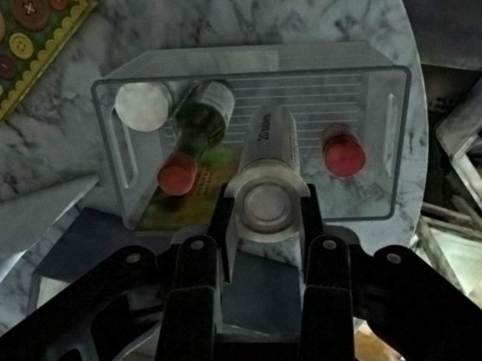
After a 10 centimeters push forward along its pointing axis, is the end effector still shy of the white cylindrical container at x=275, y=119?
no

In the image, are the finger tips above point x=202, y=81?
no

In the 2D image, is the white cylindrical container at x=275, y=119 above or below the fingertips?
above

